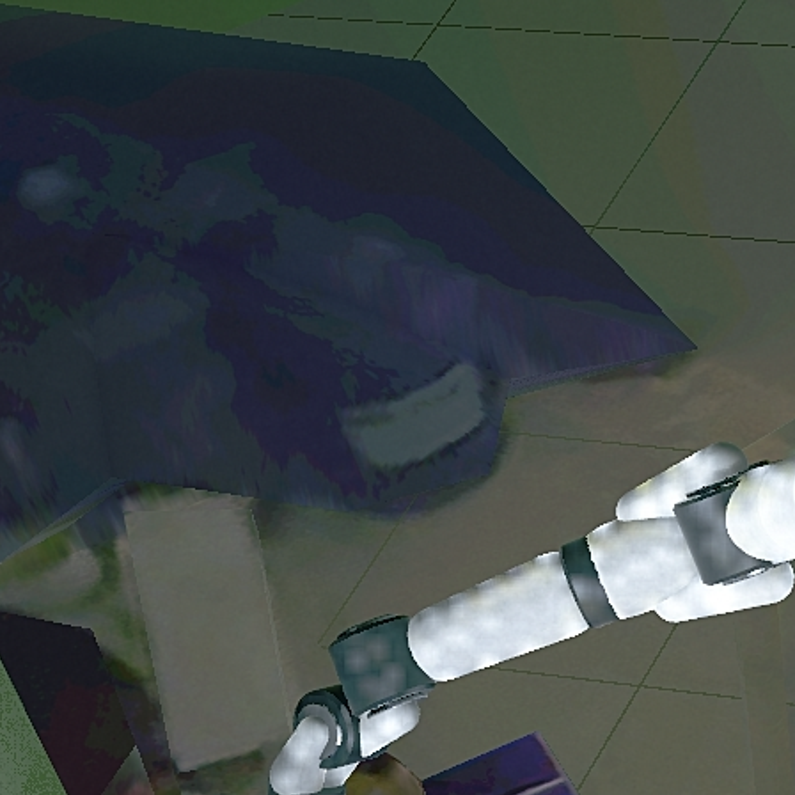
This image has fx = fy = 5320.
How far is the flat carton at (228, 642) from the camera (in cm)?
561.3
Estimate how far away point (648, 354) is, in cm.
574.4
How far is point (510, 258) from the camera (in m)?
5.773
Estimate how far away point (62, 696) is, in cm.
544.0
